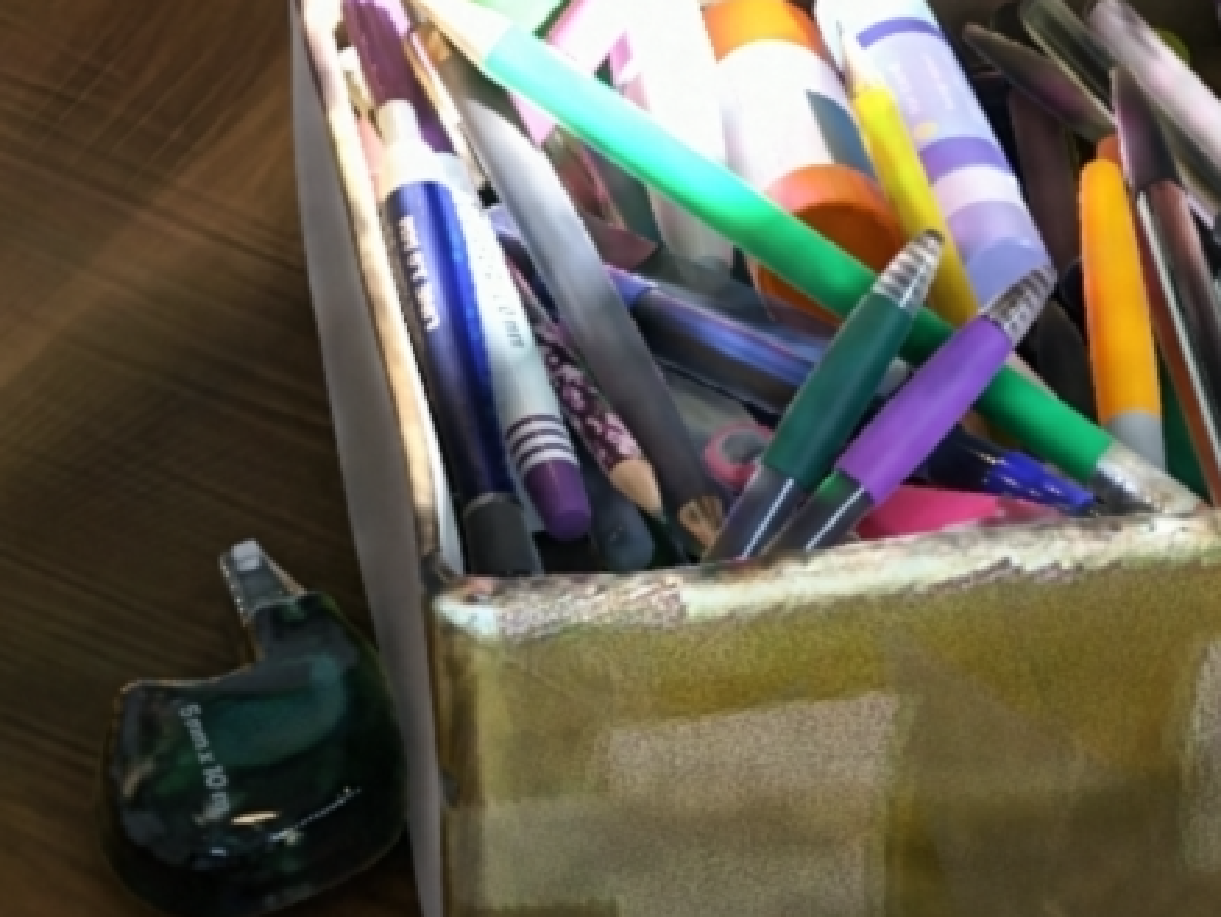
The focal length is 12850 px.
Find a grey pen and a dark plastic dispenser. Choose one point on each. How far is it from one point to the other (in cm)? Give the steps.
Grey pen: at (634, 405), depth ≈ 217.5 cm
Dark plastic dispenser: at (266, 770), depth ≈ 215.8 cm
Difference across the image ≈ 8.6 cm
Depth difference = 217.5 - 215.8 = 1.7 cm
Straight-line distance = sqrt(difference across the image^2 + depth difference^2) = sqrt(8.6^2 + 1.7^2) = 8.8 cm
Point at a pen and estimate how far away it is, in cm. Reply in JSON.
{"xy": [494, 536], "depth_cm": 214.3}
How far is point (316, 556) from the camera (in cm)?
223.0
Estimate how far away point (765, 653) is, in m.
2.08
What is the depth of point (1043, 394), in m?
2.17
